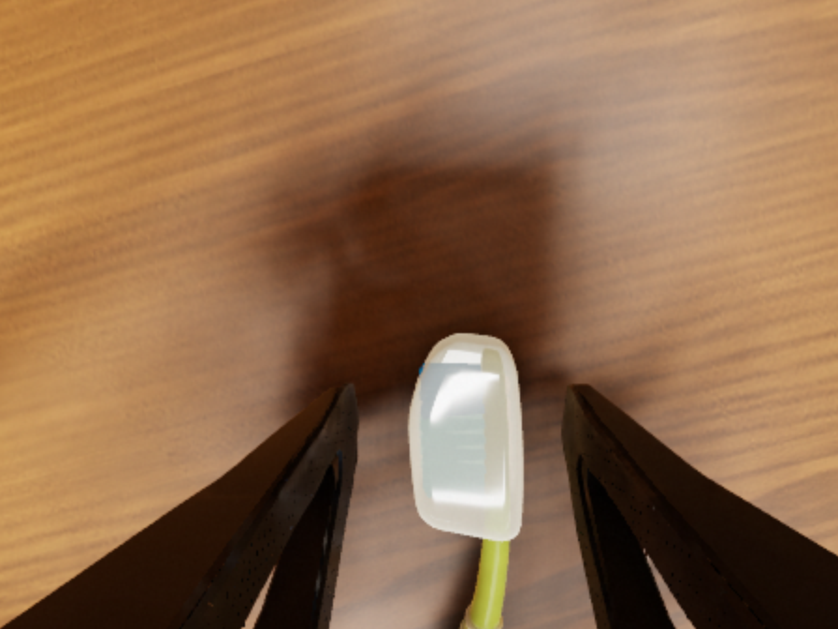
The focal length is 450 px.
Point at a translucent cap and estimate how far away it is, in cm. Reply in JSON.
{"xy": [457, 424], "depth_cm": 8.3}
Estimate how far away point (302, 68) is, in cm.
9.8
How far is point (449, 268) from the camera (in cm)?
10.0
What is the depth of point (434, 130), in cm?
9.8
